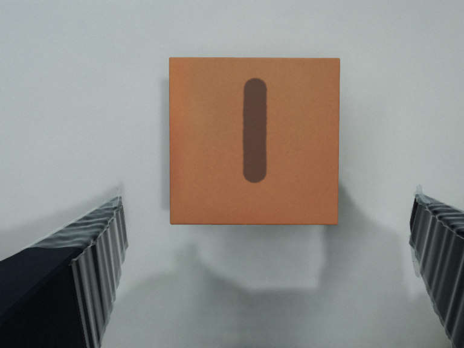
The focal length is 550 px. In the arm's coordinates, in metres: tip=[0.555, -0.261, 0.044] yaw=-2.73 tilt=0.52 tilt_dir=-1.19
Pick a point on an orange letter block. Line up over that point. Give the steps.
Orange letter block: at (283, 174)
Spot straight below the gripper: (265, 206)
Offset right in the image ~ 0.005 m
Offset up in the image ~ 0.010 m
Image right, in the arm's axes = (cos(yaw), sin(yaw)) = (cos(-2.73), sin(-2.73)) = (-0.916, -0.400)
Image up, in the arm's axes = (-sin(yaw), cos(yaw)) = (0.400, -0.916)
Move = offset right * image right + offset up * image up = 0.005 * (-0.916, -0.400) + 0.010 * (0.400, -0.916) = (-0.001, -0.011) m
Goal = tip + move = (0.555, -0.261) + (-0.001, -0.011) = (0.554, -0.272) m
Distance to move = sqrt((-0.001)**2 + (-0.011)**2) = 0.011 m
Lined up before moving (within 0.02 m)? 0.011 < 0.02, so yes
